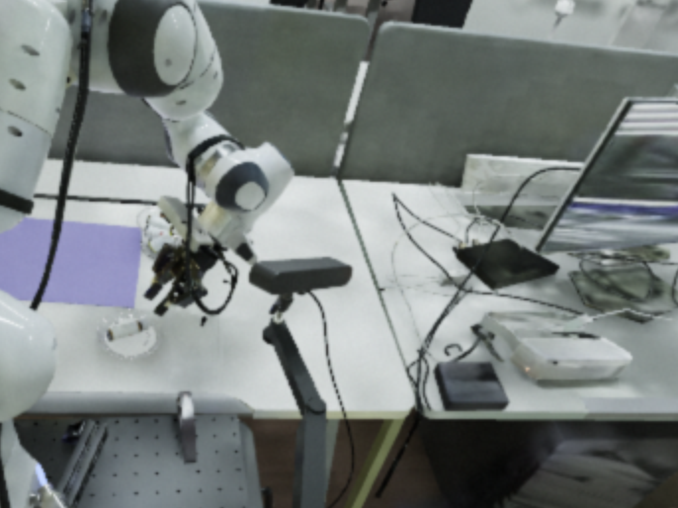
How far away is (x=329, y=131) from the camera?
63.46 inches

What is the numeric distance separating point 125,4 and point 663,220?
1.35 metres

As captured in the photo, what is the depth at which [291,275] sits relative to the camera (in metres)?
0.70

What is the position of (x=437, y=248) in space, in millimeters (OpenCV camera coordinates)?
(230, -8, 1529)

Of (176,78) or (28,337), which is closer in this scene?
(28,337)

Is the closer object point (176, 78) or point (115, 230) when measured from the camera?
point (176, 78)

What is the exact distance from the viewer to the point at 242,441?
898mm

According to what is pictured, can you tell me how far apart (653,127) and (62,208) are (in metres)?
1.15

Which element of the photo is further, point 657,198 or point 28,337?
point 657,198

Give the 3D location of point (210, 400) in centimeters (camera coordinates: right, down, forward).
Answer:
(-22.6, 25.7, 100.3)

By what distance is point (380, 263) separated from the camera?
142.4 centimetres

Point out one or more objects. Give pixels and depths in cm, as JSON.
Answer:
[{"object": "monitor", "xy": [655, 188], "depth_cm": 141.3}, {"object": "clear round container", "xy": [129, 344], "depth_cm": 104.3}, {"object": "power brick", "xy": [469, 394], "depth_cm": 113.2}, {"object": "white box", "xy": [544, 352], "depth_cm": 122.3}]

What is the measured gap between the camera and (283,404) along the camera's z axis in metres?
1.04

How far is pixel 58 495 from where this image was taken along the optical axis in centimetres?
64.6

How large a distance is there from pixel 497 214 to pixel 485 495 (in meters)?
0.75

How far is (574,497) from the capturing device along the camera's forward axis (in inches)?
61.77

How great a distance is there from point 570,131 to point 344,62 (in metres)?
0.68

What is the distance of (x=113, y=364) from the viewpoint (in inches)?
39.47
